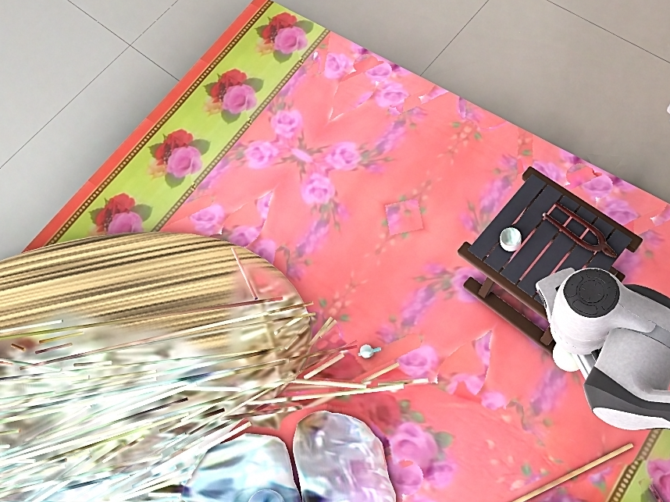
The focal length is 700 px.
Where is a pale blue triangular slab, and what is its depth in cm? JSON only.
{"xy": [244, 469], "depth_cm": 147.9}
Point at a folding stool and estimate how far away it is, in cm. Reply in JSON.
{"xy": [529, 194], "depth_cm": 142.0}
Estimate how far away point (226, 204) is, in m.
1.786
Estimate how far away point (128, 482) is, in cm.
148.6
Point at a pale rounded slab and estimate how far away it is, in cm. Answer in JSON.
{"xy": [329, 457], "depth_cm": 145.0}
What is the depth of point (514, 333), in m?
1.548
